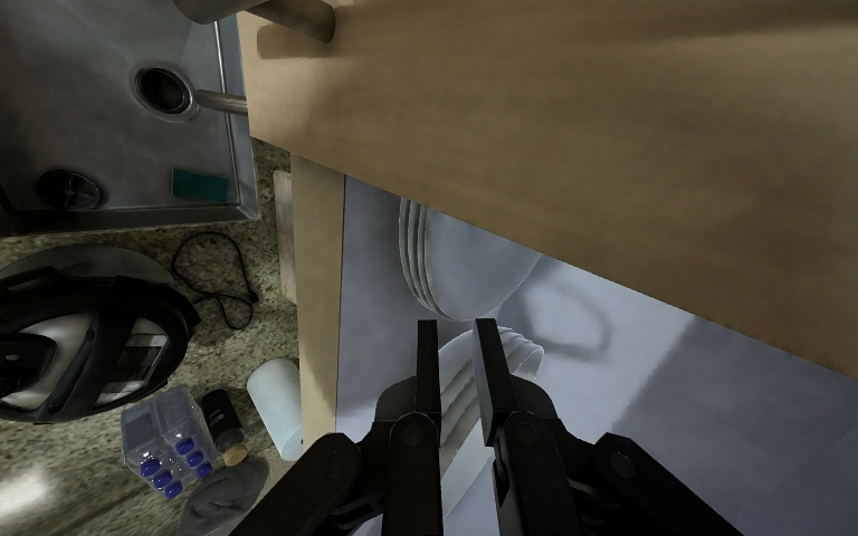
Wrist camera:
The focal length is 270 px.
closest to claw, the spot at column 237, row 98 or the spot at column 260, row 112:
The spot at column 260, row 112.
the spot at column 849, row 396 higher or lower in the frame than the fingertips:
Lower.
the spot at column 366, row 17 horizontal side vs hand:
Left.
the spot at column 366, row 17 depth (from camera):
7.5 centimeters.
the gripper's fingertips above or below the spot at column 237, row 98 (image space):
Below.
